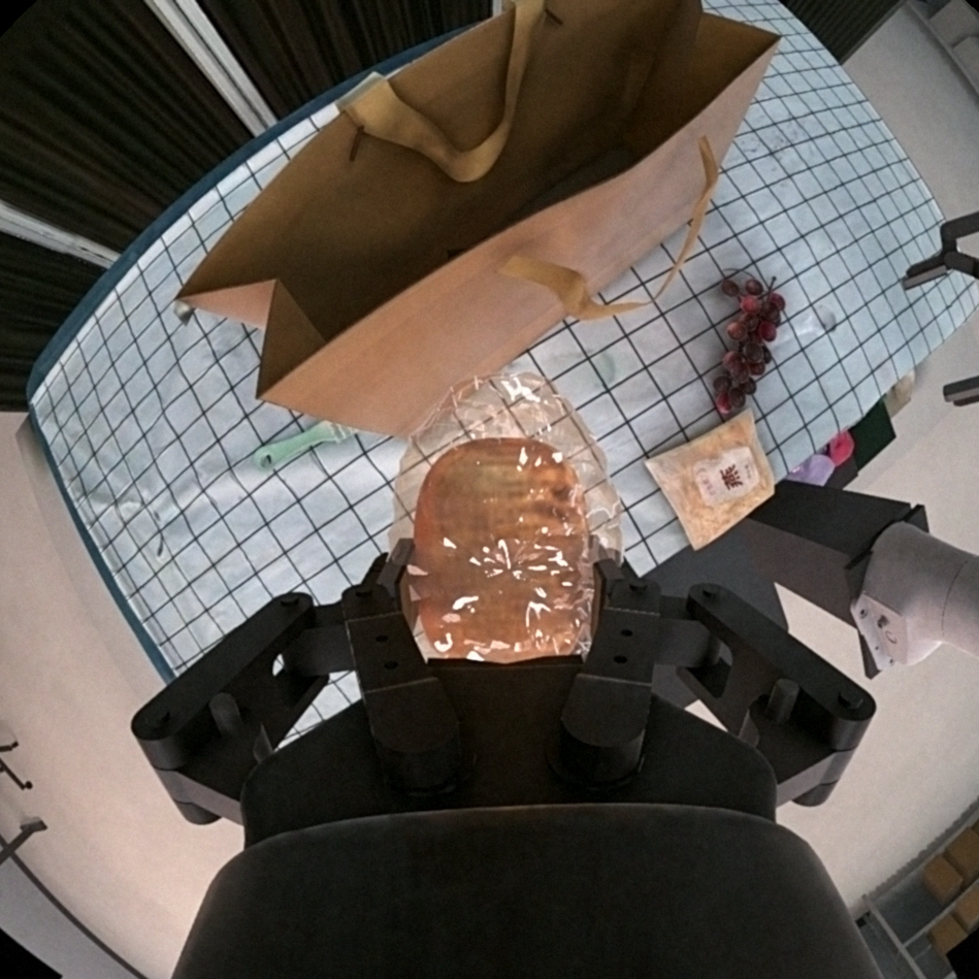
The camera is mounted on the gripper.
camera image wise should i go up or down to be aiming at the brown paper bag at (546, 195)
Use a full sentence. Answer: In my own camera frame, to point at the brown paper bag at (546, 195) I have to go up.
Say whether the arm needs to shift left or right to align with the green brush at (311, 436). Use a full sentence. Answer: With the gripper as reference, the green brush sits to the left.
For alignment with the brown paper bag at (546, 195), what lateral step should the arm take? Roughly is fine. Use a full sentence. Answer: The side offset from the fingertips to the brown paper bag at (546, 195) works out to 2in right.
